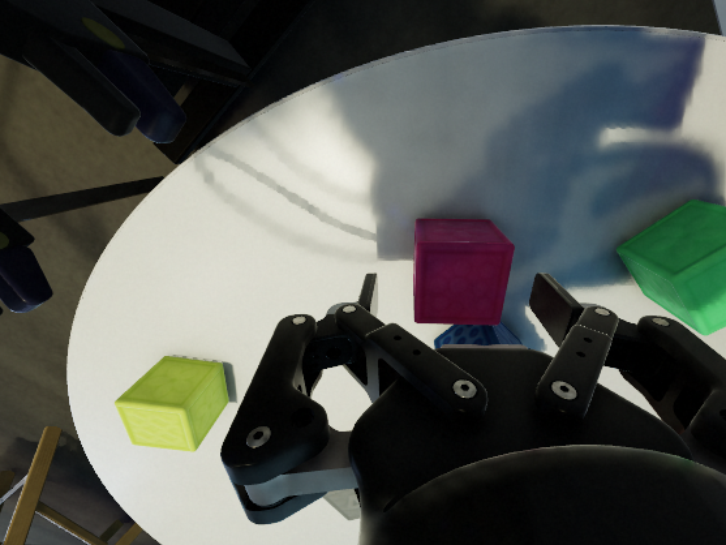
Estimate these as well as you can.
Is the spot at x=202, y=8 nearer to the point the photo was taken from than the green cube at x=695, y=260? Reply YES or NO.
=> NO
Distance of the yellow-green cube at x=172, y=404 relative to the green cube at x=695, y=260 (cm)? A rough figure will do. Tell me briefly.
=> approx 37 cm
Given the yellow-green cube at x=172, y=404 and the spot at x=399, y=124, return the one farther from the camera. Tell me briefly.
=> the yellow-green cube at x=172, y=404
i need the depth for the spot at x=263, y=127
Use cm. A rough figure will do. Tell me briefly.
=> It's 20 cm away.
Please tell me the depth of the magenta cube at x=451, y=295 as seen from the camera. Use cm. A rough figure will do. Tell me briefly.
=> Its depth is about 16 cm.
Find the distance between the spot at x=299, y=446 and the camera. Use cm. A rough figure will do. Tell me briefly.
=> The spot at x=299, y=446 sits about 7 cm away.
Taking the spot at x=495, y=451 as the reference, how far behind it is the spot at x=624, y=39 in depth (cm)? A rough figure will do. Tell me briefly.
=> The spot at x=624, y=39 is 8 cm farther back.
